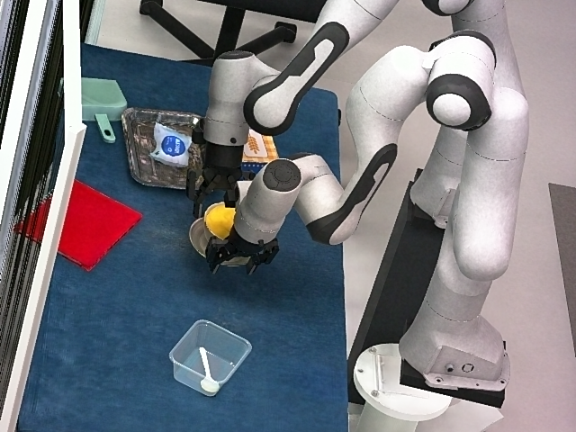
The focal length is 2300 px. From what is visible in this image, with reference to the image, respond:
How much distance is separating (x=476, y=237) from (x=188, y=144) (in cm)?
87.3

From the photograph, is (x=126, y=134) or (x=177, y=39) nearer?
(x=126, y=134)

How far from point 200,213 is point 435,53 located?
2.238 ft

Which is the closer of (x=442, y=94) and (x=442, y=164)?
(x=442, y=94)

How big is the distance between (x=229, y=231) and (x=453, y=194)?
24.15 inches

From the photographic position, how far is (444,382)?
4412 mm

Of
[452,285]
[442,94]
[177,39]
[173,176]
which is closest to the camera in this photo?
[442,94]

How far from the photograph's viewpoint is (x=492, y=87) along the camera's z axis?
4.081 meters

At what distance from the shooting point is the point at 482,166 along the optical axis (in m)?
4.132

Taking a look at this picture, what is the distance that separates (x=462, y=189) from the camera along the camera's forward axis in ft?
13.762

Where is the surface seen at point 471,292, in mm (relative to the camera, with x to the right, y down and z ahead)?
(344, 145, 4313)

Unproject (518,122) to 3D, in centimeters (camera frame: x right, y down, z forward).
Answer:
(41.1, -16.6, 408.3)

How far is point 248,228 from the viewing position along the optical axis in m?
4.288

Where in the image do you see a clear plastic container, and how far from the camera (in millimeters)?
[216,346], 4351 millimeters

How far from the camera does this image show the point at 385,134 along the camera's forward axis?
414.2cm

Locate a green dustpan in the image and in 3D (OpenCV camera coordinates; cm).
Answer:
[110, 102], at (-37.6, -24.1, 485.1)

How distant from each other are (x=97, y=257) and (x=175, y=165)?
35.8cm

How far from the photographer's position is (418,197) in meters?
4.833

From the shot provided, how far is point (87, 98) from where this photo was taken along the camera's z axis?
4.841 m
